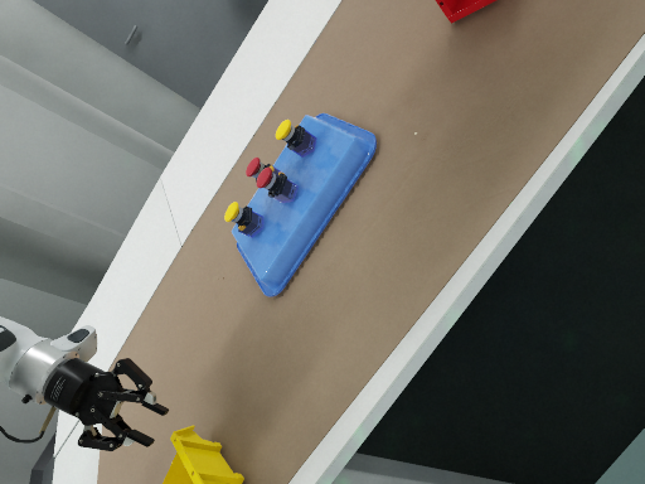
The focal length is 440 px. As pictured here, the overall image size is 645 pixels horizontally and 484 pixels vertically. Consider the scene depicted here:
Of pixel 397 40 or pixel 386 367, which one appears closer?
pixel 386 367

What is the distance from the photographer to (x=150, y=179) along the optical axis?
7.947 ft

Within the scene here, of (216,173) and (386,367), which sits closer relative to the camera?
(386,367)

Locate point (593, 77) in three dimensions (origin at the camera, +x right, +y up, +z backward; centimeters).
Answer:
(28.7, 17.4, -46.8)

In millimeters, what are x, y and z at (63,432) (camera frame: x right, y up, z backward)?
(-811, -598, -1388)

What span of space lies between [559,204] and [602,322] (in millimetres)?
360

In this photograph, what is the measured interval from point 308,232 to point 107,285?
127.0 cm

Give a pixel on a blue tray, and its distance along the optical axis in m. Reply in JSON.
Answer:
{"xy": [292, 222], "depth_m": 0.750}

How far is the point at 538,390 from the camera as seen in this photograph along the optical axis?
1103mm

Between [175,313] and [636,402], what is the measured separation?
1.05 meters

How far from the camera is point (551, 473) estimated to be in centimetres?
101.0

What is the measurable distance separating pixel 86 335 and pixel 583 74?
2.586ft

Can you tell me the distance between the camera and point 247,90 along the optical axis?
1.34m

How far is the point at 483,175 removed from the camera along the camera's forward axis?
20.80 inches

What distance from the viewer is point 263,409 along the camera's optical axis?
66.0 centimetres

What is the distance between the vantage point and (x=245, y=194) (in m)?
1.04

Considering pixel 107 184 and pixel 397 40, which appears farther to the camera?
pixel 107 184

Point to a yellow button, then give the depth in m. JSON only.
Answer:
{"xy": [305, 144], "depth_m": 0.784}

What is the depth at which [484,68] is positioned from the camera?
1.989ft

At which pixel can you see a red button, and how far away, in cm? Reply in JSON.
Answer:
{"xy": [281, 193], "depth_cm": 75.8}
